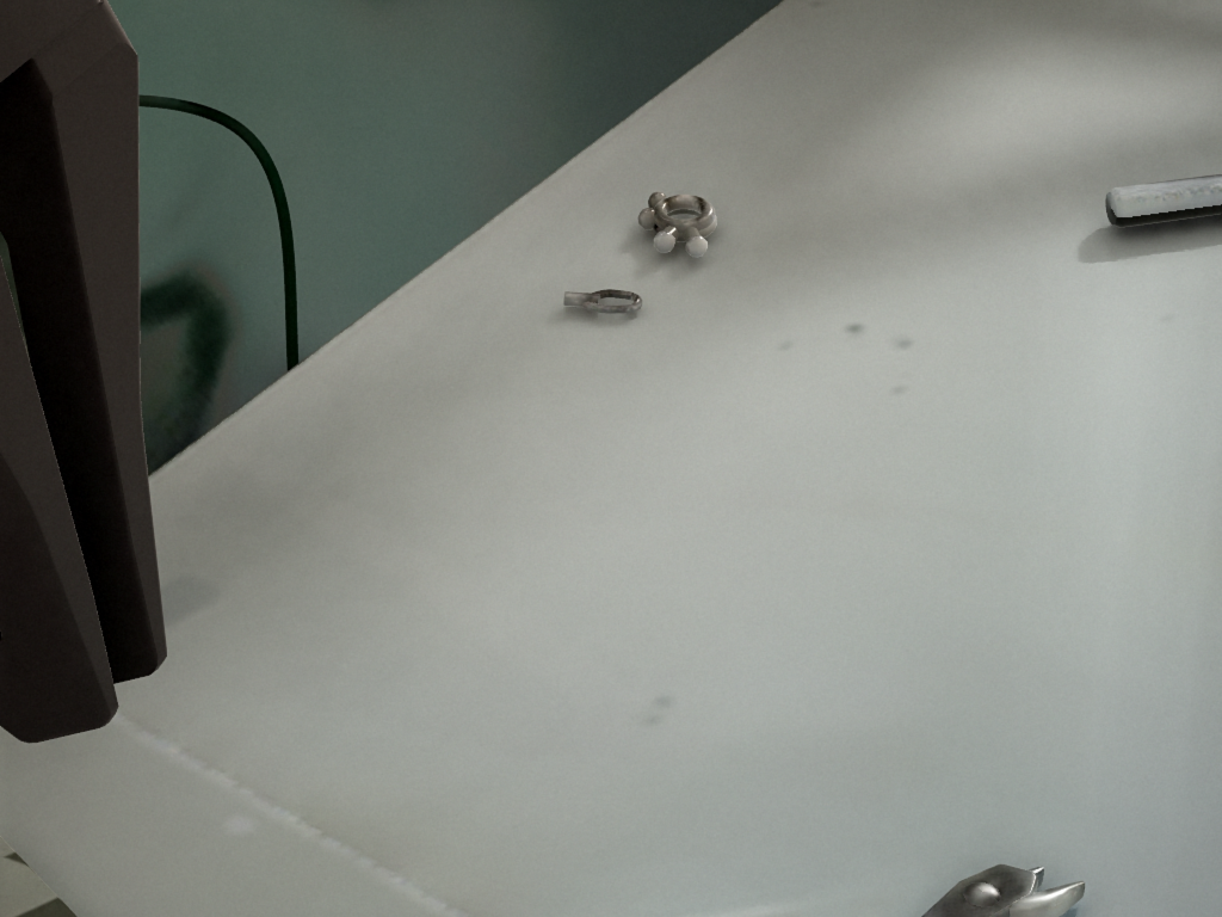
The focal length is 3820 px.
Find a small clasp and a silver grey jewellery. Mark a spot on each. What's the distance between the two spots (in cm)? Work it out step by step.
Small clasp: pixel (591, 305), depth ≈ 61.6 cm
Silver grey jewellery: pixel (703, 210), depth ≈ 63.5 cm
Offset in the image plane ≈ 2.5 cm
Depth offset = 63.5 - 61.6 = 1.9 cm
Straight-line distance = sqrt(offset in the image plane^2 + depth offset^2) = sqrt(2.5^2 + 1.9^2) = 3.1 cm
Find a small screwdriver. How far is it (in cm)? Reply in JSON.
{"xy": [1124, 214], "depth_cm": 63.0}
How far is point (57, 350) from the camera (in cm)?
43.8
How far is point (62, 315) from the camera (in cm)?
43.6
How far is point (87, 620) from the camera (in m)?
0.441
